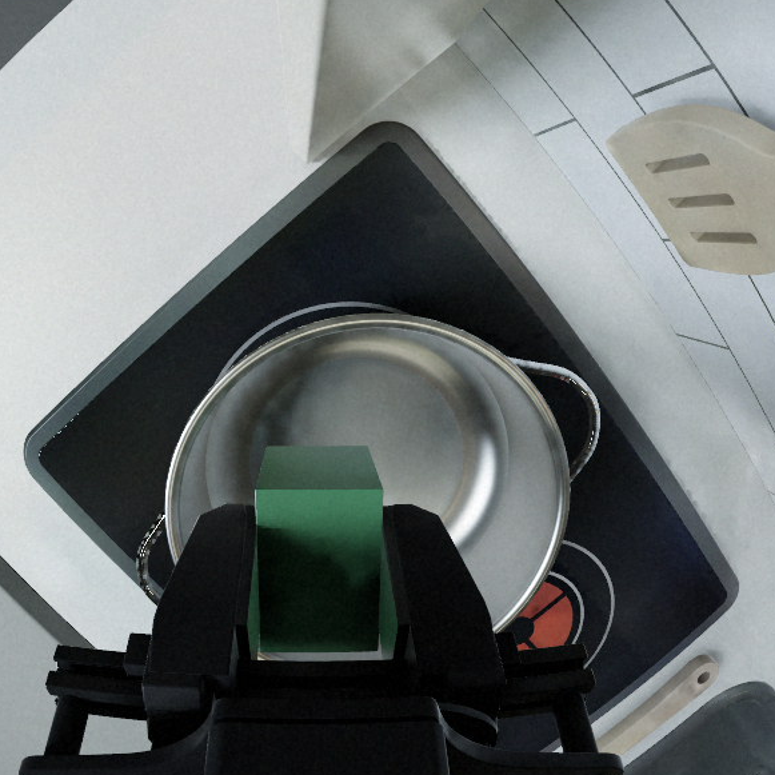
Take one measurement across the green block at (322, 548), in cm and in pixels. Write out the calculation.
Real size ≈ 2.6 cm
Edge pixels: (257, 548), (381, 548)
Size in pixels = 381 − 257 = 124 px
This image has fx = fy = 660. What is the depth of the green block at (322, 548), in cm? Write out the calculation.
Depth = focal length × real size / size in pixels = 660 × 2.6 / 124 = 13.8 cm
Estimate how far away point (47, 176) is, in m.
0.222
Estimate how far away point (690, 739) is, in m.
0.336
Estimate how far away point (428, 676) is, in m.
0.094
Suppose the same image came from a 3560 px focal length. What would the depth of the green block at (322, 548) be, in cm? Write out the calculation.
Depth = focal length × real size / size in pixels = 3560 × 2.6 / 124 = 74.6 cm
